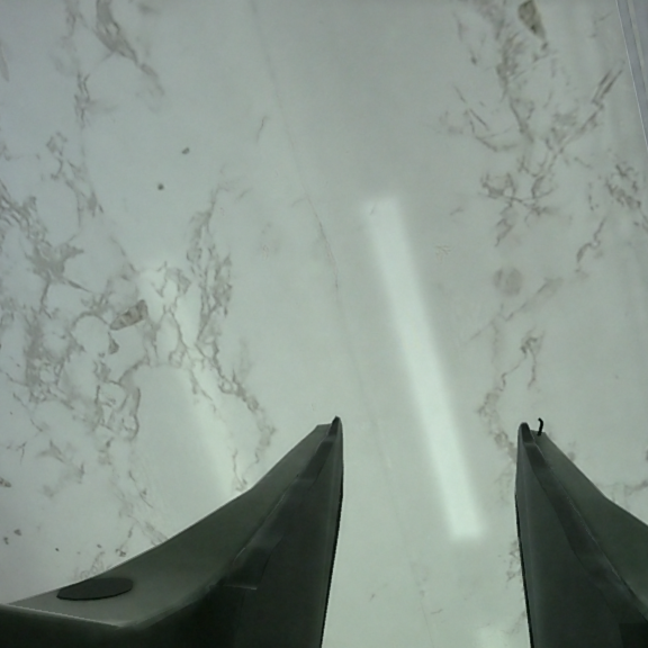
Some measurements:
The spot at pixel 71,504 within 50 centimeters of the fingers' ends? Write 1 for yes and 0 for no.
1
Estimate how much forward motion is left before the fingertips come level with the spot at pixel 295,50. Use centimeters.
21.3 centimeters
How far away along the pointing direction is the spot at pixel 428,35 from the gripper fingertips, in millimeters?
205 millimeters
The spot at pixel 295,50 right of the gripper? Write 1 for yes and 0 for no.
0
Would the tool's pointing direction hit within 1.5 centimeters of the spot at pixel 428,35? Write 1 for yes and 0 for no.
0
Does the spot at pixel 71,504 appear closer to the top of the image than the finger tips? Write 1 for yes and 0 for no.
0
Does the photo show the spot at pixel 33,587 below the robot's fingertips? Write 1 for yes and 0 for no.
1
